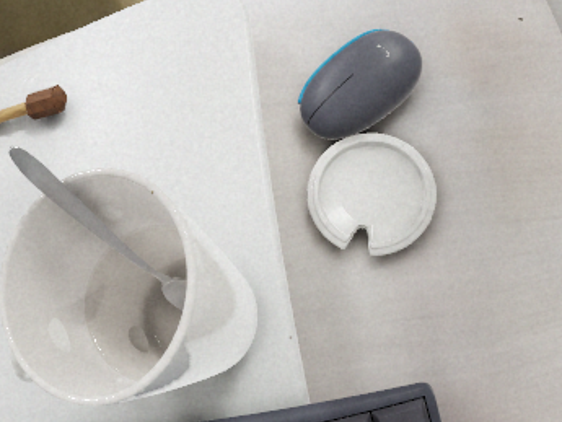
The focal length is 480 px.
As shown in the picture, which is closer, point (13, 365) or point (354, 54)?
point (13, 365)

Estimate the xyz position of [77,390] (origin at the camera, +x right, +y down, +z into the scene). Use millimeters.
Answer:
(-75, 62, 156)

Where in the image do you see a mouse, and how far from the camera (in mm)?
(364, 85), 326 mm

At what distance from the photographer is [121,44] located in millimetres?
347

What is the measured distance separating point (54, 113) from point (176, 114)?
9.9 centimetres

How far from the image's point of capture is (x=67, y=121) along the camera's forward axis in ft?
1.095

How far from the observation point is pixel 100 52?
0.348 metres

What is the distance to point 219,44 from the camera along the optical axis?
33.0cm

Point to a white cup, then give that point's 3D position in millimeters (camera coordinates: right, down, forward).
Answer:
(54, 318), at (-99, 44, 189)

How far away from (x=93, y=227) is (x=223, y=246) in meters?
0.108

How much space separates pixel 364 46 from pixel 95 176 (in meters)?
0.234

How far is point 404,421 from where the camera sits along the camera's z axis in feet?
0.714

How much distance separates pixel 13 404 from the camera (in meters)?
0.278

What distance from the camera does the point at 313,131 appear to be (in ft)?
1.128

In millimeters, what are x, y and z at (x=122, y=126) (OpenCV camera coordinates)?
(-112, -59, 323)

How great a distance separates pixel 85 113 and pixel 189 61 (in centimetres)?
8.6

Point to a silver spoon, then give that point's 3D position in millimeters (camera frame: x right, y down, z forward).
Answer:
[41, 173], at (-86, -14, 159)

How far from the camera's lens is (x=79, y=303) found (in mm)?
211

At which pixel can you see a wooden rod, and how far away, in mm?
[33, 108], 322 mm
